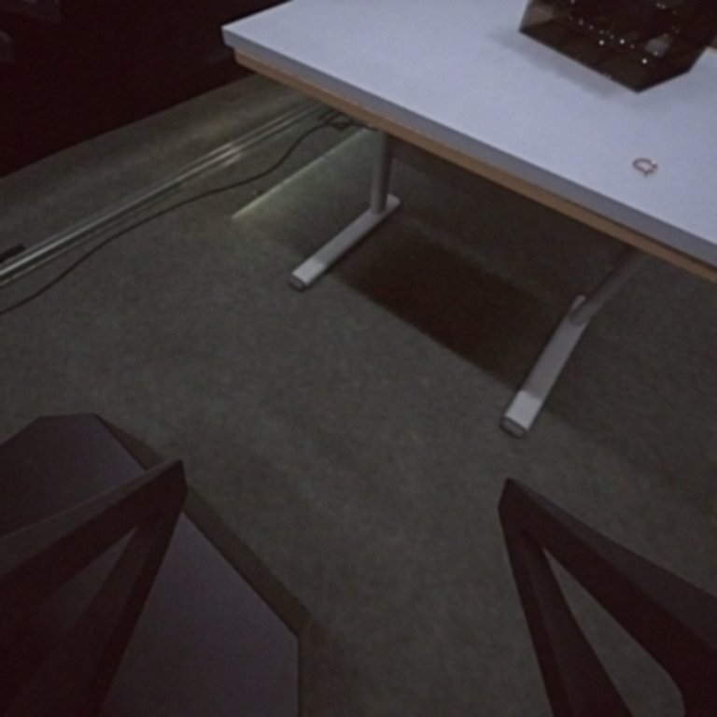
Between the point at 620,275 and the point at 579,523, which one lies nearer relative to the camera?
the point at 579,523

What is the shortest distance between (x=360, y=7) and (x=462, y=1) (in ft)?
0.639

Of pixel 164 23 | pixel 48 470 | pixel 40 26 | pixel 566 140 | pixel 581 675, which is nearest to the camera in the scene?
pixel 581 675

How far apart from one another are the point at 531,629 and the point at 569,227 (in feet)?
3.240

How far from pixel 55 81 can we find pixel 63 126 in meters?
0.120

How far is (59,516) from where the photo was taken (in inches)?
2.87

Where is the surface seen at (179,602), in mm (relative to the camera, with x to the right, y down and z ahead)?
(-241, 329, 484)

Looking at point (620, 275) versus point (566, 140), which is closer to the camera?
point (566, 140)

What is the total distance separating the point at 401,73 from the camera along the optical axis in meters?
0.509

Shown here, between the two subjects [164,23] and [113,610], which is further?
[164,23]

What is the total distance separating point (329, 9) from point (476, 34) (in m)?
0.252

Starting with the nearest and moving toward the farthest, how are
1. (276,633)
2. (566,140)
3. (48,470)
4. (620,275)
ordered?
(566,140) < (276,633) < (48,470) < (620,275)

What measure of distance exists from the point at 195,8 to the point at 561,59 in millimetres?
1238

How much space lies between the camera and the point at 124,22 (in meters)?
1.048

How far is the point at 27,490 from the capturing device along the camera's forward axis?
544mm

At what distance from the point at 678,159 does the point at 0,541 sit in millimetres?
641

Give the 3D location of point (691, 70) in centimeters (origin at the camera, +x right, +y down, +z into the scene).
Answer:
(51.5, -44.6, 55.5)

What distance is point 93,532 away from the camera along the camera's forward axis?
74 millimetres

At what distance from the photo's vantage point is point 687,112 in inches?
19.27

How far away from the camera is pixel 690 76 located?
1.789 feet

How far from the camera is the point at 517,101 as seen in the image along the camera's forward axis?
48.4 cm

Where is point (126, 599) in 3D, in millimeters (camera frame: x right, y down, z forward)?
(-56, 58, 87)

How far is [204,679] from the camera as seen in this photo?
0.447m
